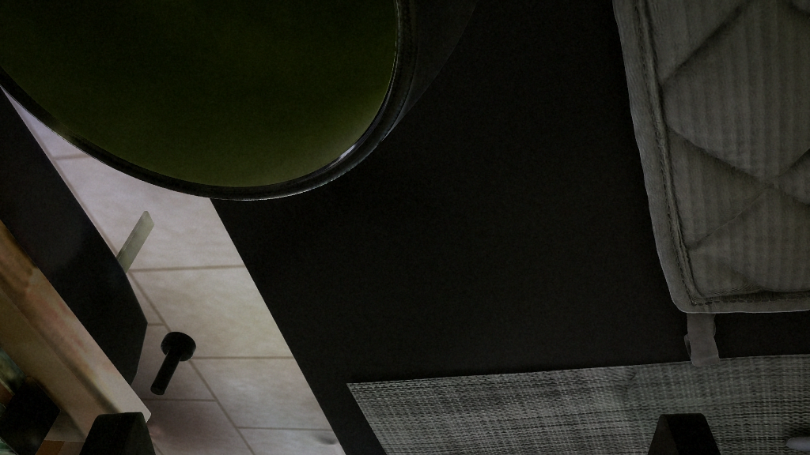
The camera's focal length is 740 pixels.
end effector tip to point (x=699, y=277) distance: 18 centimeters.
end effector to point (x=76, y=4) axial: 7 centimeters.
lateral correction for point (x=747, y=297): Right by 13 centimeters.
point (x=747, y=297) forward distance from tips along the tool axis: 12 centimeters.
